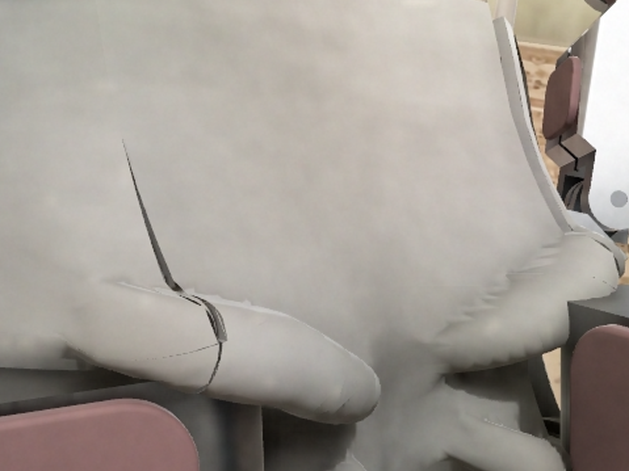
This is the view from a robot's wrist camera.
The distance from the camera to the spot at (x=460, y=298) is 14.4 cm.
The spot at (x=223, y=402) lies at a distance from the spot at (x=436, y=68) of about 7.9 cm.
The distance from the camera to the spot at (x=424, y=364) is 14.2 cm.
The spot at (x=25, y=294) has a depth from the camera of 10.7 cm.
